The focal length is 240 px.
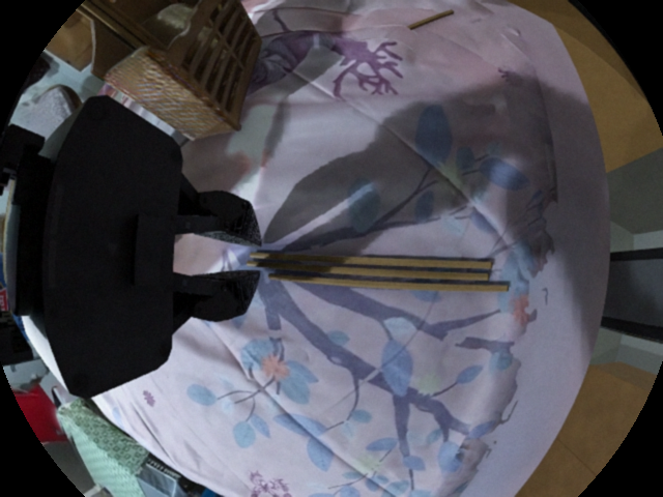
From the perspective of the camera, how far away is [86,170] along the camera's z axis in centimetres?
3.4

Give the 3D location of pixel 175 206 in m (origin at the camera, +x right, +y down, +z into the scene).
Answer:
(-0.054, -0.015, 0.071)

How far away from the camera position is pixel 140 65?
9.7cm

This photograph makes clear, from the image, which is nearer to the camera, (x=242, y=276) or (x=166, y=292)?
(x=166, y=292)

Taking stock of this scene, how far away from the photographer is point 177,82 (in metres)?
0.128

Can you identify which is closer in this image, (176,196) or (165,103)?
(176,196)

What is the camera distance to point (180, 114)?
0.568 ft

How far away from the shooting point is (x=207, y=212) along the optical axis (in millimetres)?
114

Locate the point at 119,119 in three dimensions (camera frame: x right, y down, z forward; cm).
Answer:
(-5.8, -3.5, 4.1)

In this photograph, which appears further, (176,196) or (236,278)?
(236,278)

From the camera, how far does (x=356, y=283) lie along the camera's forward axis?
0.186m

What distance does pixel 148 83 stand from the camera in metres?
0.119

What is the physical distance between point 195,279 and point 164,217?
0.147 feet

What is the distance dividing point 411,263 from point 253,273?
12.1 cm

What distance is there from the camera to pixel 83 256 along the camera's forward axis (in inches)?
1.41

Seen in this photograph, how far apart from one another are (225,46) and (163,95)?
7.8 centimetres

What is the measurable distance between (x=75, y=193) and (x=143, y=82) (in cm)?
17.0
